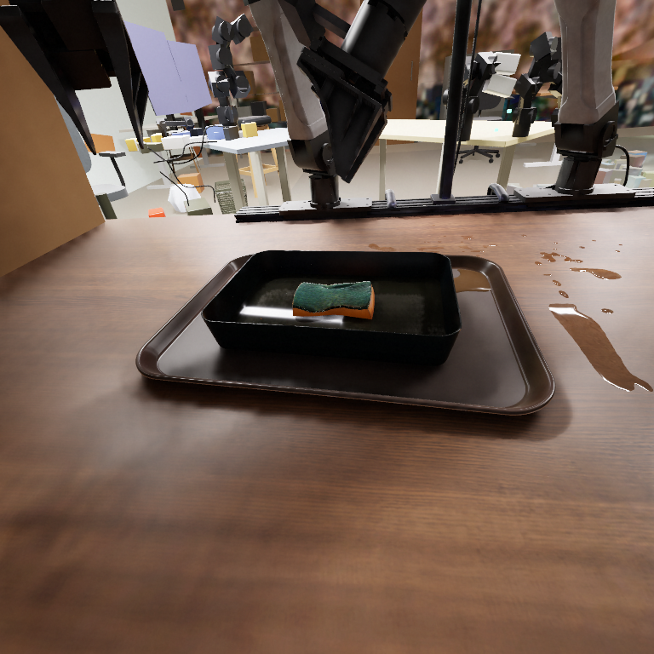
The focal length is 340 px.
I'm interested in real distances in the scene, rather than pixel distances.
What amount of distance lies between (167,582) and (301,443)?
4.73 inches

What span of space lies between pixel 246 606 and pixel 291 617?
2.7cm

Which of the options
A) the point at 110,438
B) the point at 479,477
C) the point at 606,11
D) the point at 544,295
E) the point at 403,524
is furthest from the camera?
the point at 606,11

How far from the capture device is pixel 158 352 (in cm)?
38.1

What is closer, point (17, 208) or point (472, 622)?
point (472, 622)

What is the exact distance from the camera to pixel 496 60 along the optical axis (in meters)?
1.326

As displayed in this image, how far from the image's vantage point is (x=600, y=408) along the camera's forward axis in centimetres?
28.2

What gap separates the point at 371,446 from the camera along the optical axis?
0.269 meters

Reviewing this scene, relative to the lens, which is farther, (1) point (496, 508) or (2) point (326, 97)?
(2) point (326, 97)

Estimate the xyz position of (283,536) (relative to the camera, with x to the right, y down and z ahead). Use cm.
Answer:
(-2.8, 13.6, 21.9)

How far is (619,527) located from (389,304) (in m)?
0.273

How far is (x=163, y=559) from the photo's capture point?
214 millimetres

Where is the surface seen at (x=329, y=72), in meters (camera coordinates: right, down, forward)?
(0.002, -0.261, 0.348)

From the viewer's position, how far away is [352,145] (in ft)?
1.242

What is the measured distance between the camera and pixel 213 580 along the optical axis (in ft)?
0.665

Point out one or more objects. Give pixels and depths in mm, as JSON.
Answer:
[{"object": "large dark brown tray", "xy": [501, 341], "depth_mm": 356}, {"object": "small black tray", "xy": [410, 280], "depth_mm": 455}]

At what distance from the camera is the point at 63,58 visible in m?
0.351

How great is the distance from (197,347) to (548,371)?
354mm
